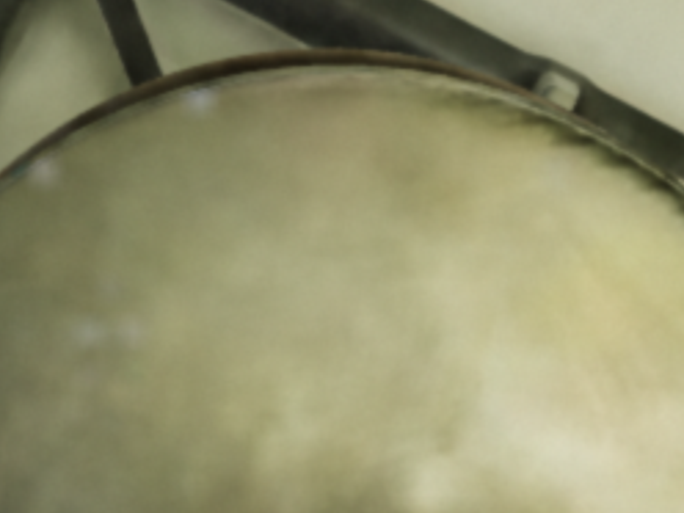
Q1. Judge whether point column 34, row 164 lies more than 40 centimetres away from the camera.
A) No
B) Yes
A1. A) No

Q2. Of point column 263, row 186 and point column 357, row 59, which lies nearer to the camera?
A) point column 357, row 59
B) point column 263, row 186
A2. B) point column 263, row 186

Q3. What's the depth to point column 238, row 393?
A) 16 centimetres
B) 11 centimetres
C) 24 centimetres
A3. A) 16 centimetres

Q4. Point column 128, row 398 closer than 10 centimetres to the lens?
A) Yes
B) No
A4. B) No

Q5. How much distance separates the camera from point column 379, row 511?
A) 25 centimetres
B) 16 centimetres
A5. B) 16 centimetres

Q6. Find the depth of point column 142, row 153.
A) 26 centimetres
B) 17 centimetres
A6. B) 17 centimetres

